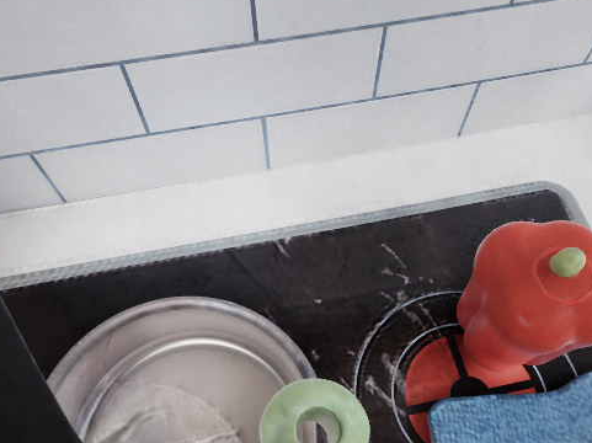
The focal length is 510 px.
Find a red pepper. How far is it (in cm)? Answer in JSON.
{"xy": [547, 311], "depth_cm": 15.6}
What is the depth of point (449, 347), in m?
0.21
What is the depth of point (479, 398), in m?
0.19
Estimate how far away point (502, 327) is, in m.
0.16
